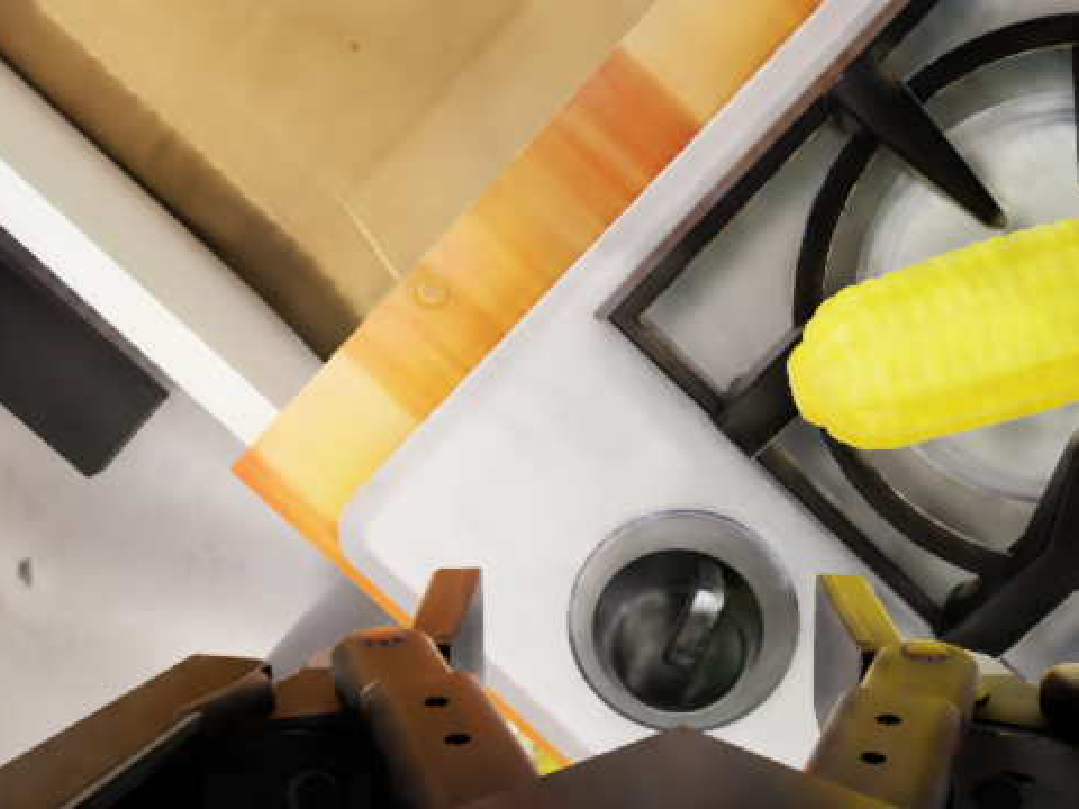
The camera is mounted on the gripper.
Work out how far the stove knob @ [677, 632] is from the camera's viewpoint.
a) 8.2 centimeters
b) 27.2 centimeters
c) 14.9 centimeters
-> b
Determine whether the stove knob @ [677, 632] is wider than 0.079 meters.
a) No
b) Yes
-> a
